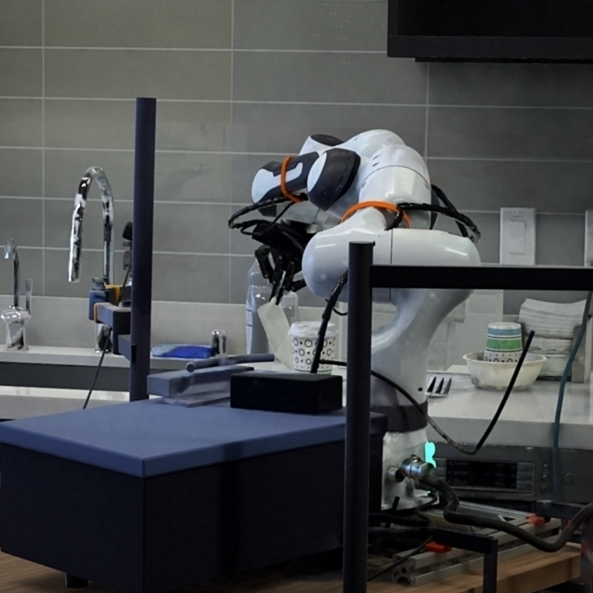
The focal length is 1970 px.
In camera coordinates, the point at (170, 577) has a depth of 2.34 m.
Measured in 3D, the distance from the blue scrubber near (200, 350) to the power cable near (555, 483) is 0.95 m.
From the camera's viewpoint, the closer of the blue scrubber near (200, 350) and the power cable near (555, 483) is the power cable.
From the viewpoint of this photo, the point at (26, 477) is 2.47 m away.
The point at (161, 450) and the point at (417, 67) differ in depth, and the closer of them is the point at (161, 450).
